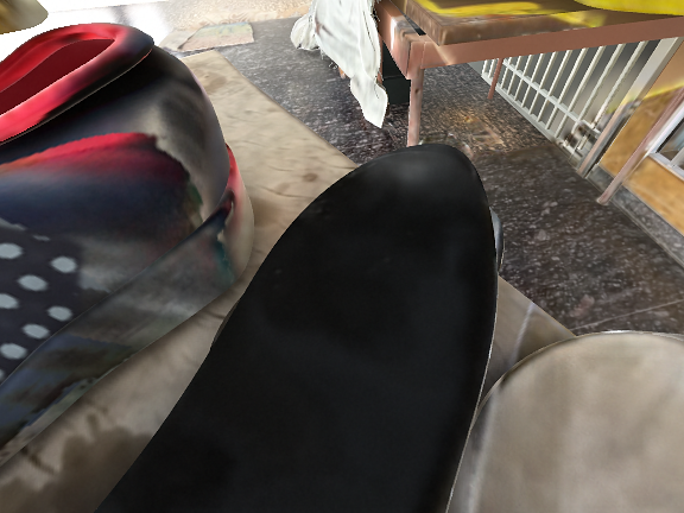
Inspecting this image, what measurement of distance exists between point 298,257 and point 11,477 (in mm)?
109

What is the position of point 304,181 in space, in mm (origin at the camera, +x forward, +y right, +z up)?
(175, -19, 43)

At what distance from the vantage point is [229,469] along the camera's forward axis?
0.225ft

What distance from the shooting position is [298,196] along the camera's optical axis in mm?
167

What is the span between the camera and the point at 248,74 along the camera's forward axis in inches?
59.85

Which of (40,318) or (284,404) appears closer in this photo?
(284,404)

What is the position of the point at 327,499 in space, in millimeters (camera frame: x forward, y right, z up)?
(63, -2, -50)

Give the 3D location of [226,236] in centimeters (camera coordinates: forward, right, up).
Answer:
(12.7, -4.5, 0.8)

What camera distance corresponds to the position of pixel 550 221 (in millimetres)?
803

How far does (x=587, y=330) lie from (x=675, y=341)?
2.298 feet

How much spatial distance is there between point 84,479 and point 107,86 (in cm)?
11.7

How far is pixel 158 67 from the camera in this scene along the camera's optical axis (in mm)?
105

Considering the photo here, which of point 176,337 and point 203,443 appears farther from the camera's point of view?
point 176,337

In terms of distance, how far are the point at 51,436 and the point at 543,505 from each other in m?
0.150

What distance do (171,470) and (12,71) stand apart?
5.12 inches

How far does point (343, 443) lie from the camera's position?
7.0cm

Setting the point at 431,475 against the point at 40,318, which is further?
the point at 40,318

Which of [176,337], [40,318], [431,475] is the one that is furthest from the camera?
[176,337]

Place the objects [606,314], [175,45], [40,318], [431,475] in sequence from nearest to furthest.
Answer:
1. [431,475]
2. [40,318]
3. [606,314]
4. [175,45]

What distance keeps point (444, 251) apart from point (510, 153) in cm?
110.0

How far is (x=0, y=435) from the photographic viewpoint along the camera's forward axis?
0.098m

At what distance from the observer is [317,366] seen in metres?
0.084

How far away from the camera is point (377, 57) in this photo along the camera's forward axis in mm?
569
